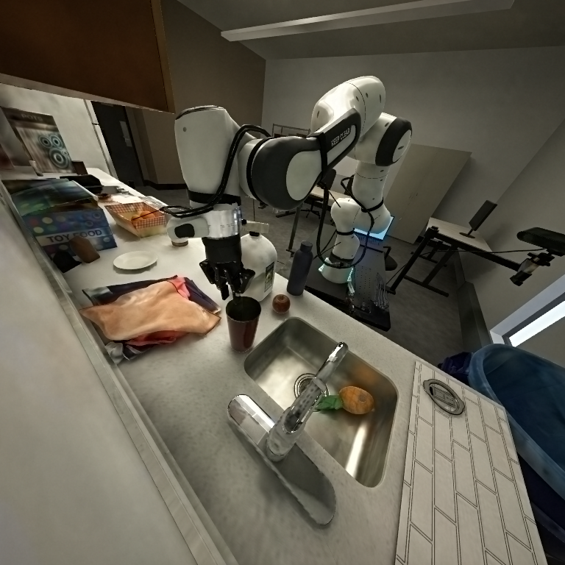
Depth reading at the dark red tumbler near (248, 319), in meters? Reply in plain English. Looks like 0.529 meters.
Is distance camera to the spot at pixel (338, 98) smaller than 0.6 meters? Yes.
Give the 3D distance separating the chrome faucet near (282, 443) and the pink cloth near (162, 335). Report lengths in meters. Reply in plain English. Looks like 0.389 meters.
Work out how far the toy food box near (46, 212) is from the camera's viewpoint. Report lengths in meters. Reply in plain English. About 0.626 meters.
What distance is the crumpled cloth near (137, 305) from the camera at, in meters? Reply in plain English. The camera is 0.477 meters from the crumpled cloth near (137, 305).
